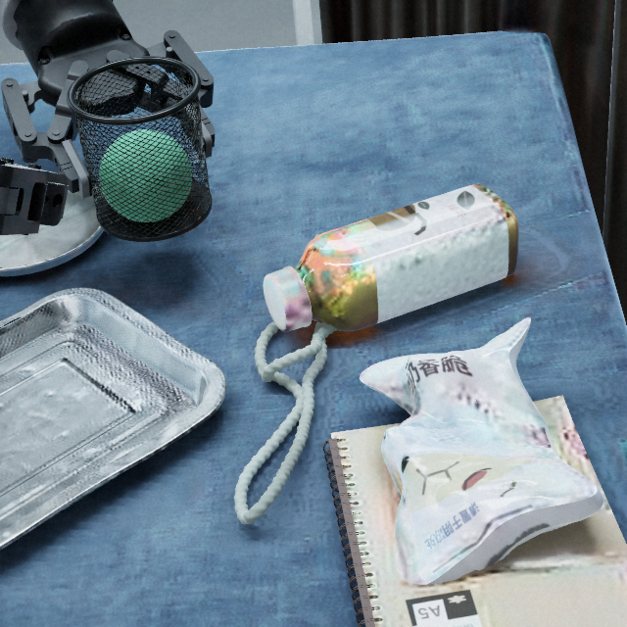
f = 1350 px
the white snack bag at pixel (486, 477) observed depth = 28.7 inches
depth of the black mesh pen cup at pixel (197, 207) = 37.2 inches
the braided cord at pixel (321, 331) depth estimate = 35.3 inches
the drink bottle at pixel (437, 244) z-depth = 35.4 inches
